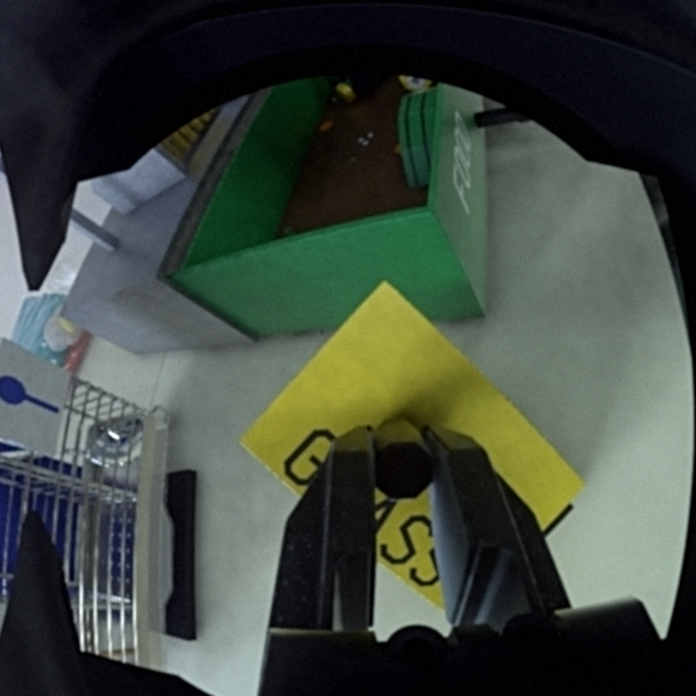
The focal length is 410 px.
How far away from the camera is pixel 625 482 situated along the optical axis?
145 mm

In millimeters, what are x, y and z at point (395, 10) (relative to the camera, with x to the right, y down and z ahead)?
(2, -15, 14)

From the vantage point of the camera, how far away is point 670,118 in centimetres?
1.3

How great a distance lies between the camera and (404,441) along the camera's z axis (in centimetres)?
8.8

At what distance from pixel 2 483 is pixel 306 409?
25.6 centimetres

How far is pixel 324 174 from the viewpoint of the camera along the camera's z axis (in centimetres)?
30.4

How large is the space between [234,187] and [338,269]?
126 millimetres

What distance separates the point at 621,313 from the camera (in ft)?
0.576

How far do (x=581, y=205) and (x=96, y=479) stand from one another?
394 millimetres

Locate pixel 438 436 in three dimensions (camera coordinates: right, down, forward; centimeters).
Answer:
(2.1, 2.0, 9.1)

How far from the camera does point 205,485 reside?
0.879 feet

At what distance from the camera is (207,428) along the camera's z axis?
0.290 metres

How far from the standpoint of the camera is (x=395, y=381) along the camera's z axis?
0.377 ft

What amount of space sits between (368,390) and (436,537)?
46 mm

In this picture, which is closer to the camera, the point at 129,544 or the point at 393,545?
the point at 393,545

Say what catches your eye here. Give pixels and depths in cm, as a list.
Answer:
- spoon sign [25, 386]: 16.8 cm
- wire basket [136, 516]: 22.0 cm

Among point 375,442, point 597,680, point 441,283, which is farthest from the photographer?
point 441,283

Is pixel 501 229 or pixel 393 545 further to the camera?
pixel 501 229
